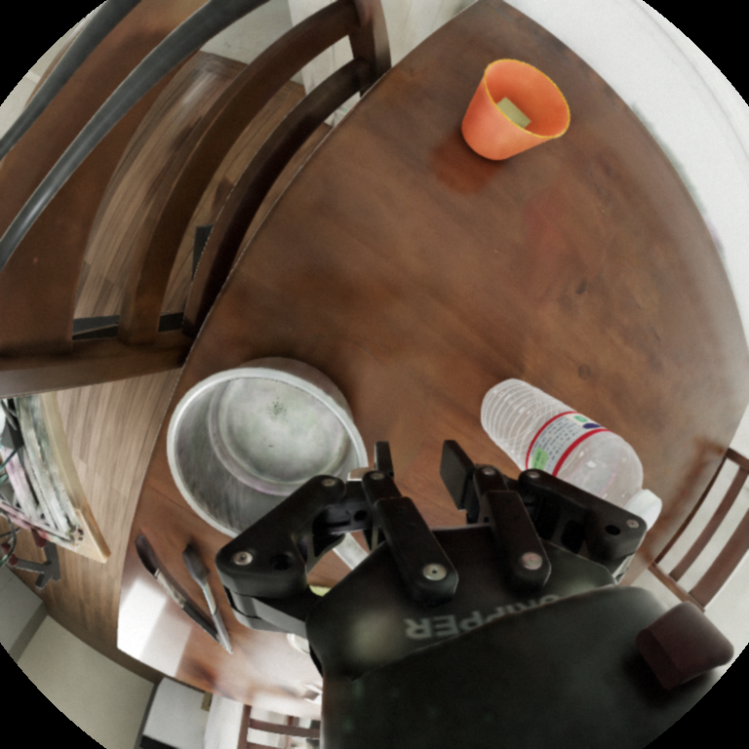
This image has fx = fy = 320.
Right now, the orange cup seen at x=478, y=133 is 255 millimetres from the gripper tips.
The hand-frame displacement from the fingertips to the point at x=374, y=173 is 17 millimetres left, 200 millimetres up and 112 millimetres forward.
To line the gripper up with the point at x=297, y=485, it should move 93 millimetres left and 91 millimetres down.
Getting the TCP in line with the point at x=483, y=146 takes 77 millimetres right and 227 millimetres up.
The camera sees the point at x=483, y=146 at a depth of 215 millimetres.
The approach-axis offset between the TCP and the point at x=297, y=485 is 122 millimetres.
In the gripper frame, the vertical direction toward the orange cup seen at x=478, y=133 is up.
